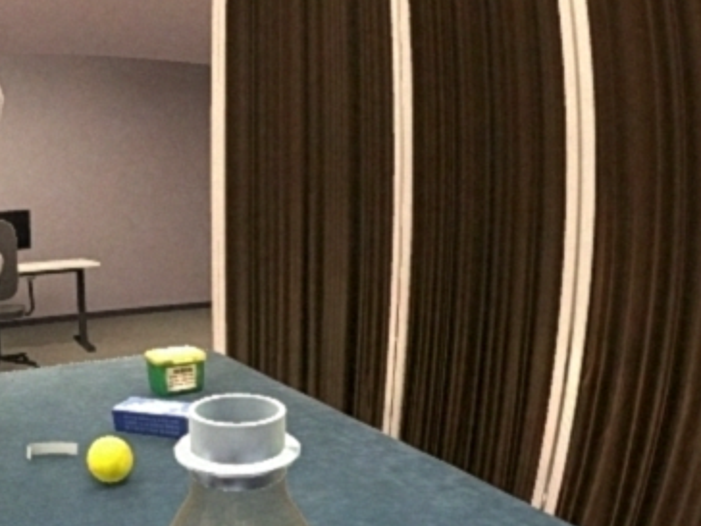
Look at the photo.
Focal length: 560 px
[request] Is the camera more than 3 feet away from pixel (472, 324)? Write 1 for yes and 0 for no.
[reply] 1
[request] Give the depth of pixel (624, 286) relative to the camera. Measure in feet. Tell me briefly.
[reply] 3.0 feet.
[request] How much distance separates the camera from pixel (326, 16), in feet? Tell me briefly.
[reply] Its depth is about 4.8 feet.
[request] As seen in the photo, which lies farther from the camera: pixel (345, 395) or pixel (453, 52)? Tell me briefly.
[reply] Pixel (345, 395), it's more distant.
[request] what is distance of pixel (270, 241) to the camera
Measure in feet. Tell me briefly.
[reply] Close to 5.1 feet.
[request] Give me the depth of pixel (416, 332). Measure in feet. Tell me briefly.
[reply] The camera is 4.6 feet from pixel (416, 332).
